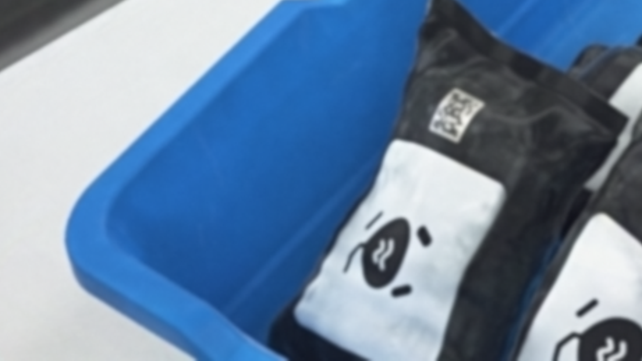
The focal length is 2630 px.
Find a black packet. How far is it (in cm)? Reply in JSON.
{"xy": [446, 265], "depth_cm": 76.3}
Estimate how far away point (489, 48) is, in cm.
80.1
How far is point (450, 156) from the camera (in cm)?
77.2
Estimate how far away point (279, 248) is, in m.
0.83
